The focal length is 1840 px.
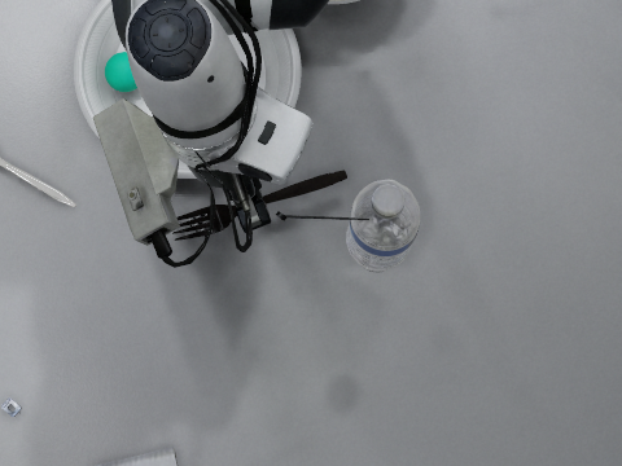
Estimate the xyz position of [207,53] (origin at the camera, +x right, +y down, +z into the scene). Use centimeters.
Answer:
(-8.2, -14.3, 146.4)

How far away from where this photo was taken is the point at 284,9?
153.1 centimetres

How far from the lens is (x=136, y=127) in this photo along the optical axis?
1.634 metres

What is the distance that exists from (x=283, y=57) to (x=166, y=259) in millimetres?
330

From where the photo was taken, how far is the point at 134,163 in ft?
5.337

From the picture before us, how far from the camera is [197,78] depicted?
147.0cm

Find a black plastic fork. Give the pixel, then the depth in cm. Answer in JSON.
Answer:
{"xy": [312, 184], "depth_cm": 179.7}

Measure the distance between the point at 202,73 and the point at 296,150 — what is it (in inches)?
5.83

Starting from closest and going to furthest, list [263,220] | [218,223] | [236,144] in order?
[236,144] → [263,220] → [218,223]

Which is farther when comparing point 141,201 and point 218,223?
point 218,223

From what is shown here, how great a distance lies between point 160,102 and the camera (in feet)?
4.910

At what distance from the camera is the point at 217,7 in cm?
150.9

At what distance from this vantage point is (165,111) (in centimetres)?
150.9

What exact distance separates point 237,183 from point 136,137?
0.329 feet

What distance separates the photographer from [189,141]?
61.44 inches

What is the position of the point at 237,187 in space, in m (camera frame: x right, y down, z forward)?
(-0.064, -0.040, 1.616)

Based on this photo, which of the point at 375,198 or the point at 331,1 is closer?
the point at 375,198

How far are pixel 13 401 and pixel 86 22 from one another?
38.5 cm
